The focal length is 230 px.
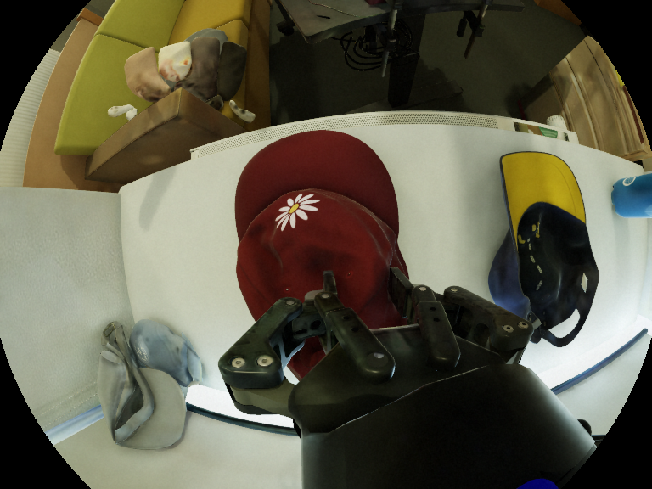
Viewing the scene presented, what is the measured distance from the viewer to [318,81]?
1038mm

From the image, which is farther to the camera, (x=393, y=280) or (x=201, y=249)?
(x=201, y=249)

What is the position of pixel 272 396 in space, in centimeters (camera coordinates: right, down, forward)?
(-1.9, 5.3, 6.8)

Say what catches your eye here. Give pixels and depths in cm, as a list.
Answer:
- grey cap (146, 392): 27.8 cm
- blue-grey cap (176, 359): 33.9 cm

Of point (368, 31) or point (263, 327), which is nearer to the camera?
point (263, 327)

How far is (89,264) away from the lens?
11.76 inches

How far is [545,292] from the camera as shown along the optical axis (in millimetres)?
206

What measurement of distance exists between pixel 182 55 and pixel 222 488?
1.060 metres

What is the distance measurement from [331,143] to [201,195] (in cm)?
23.1

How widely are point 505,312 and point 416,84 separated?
1.265 meters

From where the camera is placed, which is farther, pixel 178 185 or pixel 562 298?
pixel 178 185

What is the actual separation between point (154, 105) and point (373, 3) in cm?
61.3

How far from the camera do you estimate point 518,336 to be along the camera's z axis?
0.071 metres

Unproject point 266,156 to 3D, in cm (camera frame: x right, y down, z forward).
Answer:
(-6.4, -9.5, 23.4)

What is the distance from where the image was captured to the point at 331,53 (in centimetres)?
100.9

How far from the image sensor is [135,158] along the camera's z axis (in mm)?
587

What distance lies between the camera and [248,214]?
0.812ft

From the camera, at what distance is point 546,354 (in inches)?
9.28
